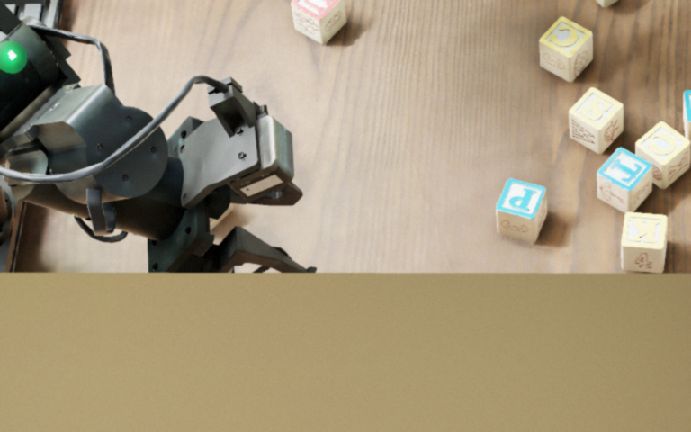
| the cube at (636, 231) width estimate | 0.03m |
